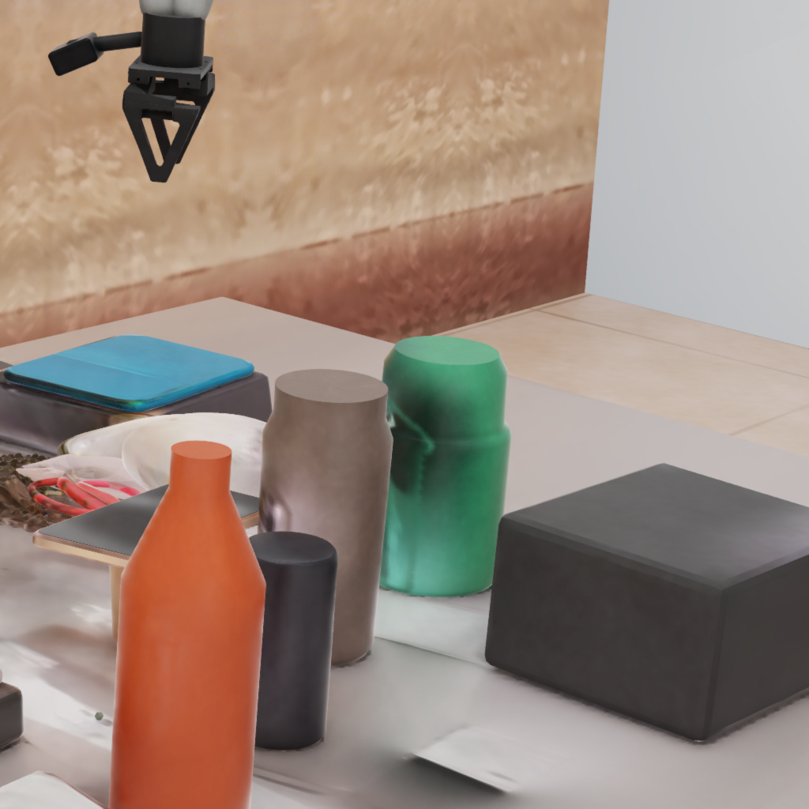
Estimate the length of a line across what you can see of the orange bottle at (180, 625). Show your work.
Physical span ≈ 8.2 cm
Opposite edges: (118, 622), (262, 630)
Apparent span = √((262 - 118)² + (630 - 622)²) = 144 px
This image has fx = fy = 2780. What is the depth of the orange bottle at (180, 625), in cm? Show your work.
Distance from the camera = focal length · physical span / apparent span = 2780 · 8.2 / 144 = 158.3 cm
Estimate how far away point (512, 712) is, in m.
1.821
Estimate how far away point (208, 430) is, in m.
2.139
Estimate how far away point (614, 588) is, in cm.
180.6
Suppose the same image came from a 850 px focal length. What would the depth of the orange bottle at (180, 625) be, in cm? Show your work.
Distance from the camera = focal length · physical span / apparent span = 850 · 8.2 / 144 = 48.4 cm
